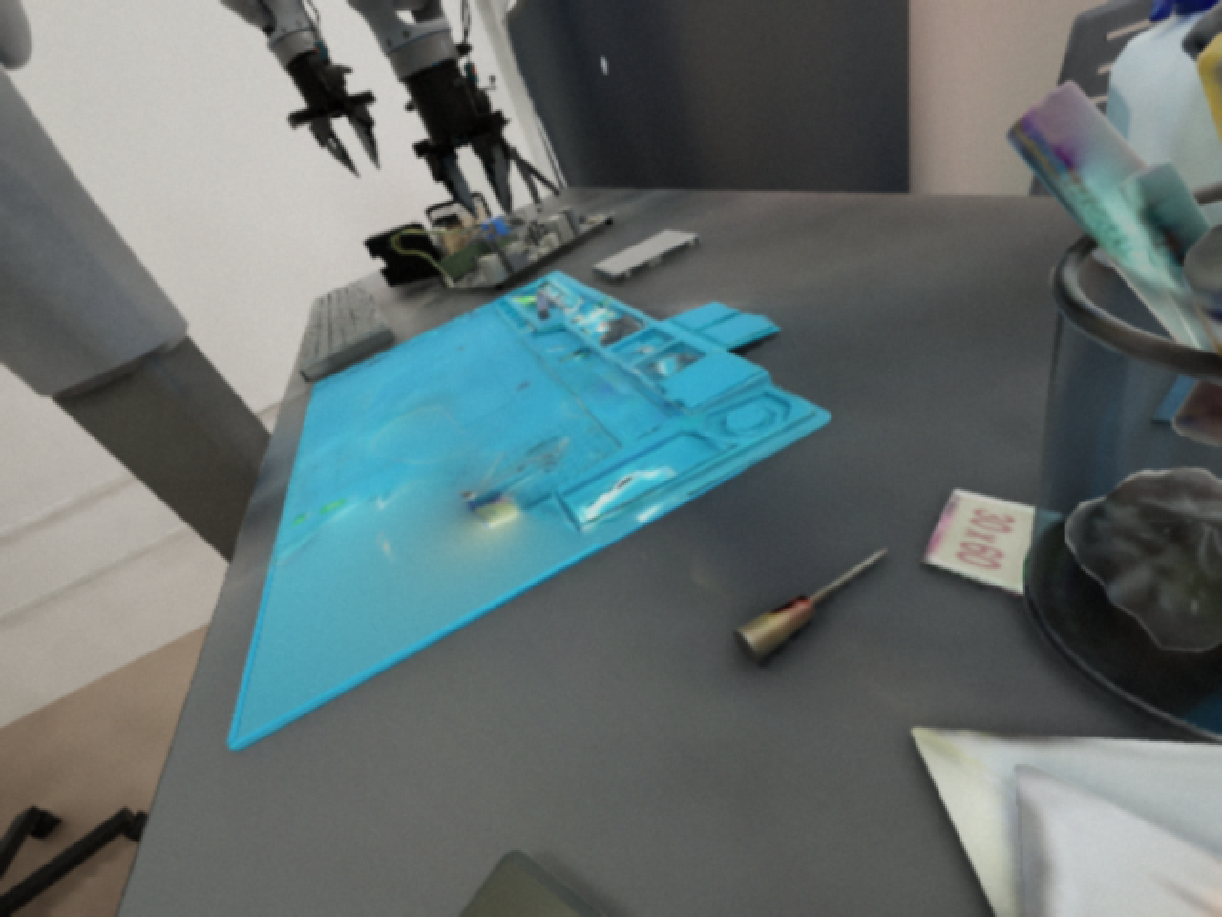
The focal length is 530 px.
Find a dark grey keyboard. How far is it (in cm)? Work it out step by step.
Location: (340, 318)
Opposite edges: (303, 345), (378, 307)
Apparent size = √((378 − 303)² + (345 − 307)²) = 84 px
Real size ≈ 10.8 cm
Depth = focal length × real size ÷ apparent size = 530 × 10.8 ÷ 84 = 68.1 cm
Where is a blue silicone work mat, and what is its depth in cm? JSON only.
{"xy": [554, 423], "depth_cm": 33.7}
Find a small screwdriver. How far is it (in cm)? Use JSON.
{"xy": [753, 639], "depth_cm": 16.5}
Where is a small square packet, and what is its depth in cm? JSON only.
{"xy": [974, 526], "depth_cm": 18.1}
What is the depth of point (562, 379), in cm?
37.6
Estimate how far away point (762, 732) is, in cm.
15.3
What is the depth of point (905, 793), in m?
0.131
